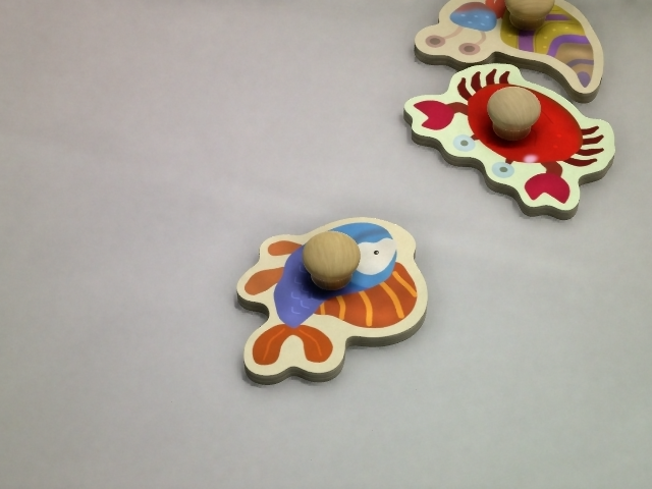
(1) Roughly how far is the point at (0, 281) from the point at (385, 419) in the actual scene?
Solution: about 10.0cm
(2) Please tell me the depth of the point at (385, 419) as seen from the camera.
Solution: about 32.8cm
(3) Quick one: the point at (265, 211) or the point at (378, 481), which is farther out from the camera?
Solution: the point at (265, 211)
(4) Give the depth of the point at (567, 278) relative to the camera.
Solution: about 35.4cm
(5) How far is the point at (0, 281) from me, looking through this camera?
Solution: about 35.5cm
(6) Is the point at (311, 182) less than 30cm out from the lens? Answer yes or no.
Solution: no
